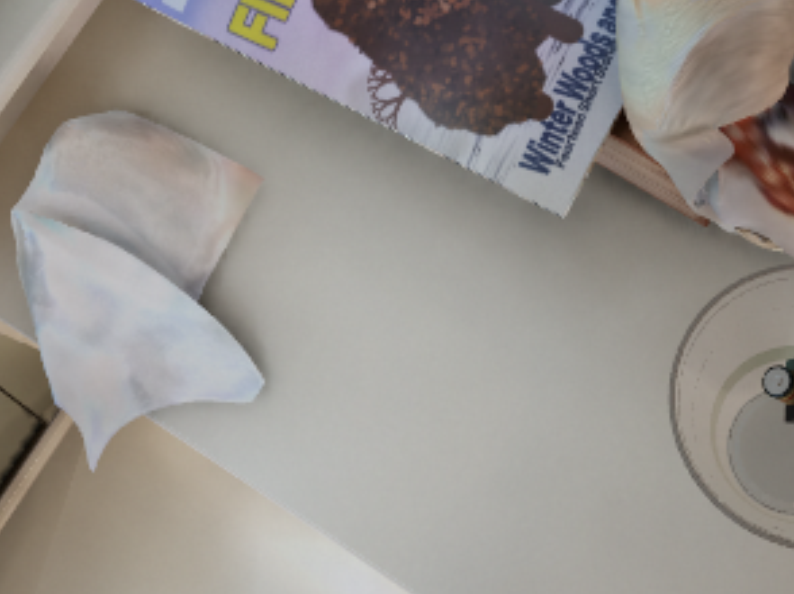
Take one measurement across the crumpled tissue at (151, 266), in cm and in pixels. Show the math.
Real size ≈ 14.2 cm
Edge pixels: (110, 111), (187, 401)
Apparent size = √((187 − 110)² + (401 − 111)²) = 300 px
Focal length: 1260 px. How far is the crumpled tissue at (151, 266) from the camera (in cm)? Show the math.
Distance from the camera = focal length × real size ÷ apparent size = 1260 × 14.2 ÷ 300 = 59.6 cm
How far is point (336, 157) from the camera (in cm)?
59.0
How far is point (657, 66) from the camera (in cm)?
45.7
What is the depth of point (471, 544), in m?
0.518
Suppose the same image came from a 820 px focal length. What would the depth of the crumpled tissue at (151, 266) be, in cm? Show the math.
Distance from the camera = focal length × real size ÷ apparent size = 820 × 14.2 ÷ 300 = 38.8 cm
